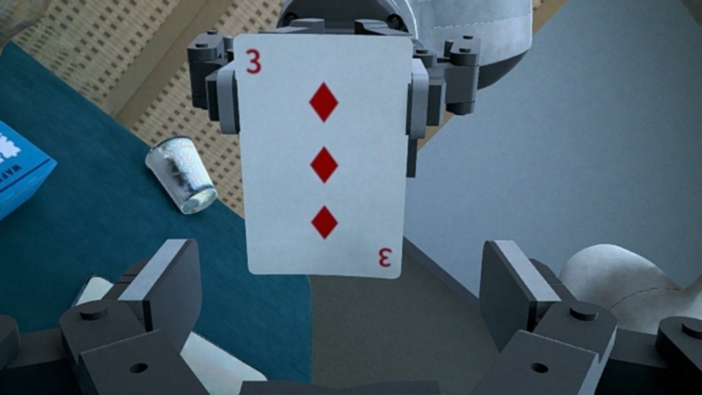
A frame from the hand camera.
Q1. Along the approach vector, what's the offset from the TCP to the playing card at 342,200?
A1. Approx. 0.048 m

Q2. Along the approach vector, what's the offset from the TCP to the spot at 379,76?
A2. Approx. 0.042 m

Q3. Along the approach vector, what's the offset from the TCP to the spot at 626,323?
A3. Approx. 0.299 m

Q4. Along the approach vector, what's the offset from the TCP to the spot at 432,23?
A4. Approx. 0.268 m

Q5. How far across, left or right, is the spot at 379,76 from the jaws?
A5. 0.013 m to the right

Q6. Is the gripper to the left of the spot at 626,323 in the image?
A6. Yes

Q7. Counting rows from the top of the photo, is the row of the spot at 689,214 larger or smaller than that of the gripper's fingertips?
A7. Smaller

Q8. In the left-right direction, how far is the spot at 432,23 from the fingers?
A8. 0.064 m to the right

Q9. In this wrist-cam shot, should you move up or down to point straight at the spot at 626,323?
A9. Down

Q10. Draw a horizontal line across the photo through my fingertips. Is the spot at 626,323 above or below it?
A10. Below

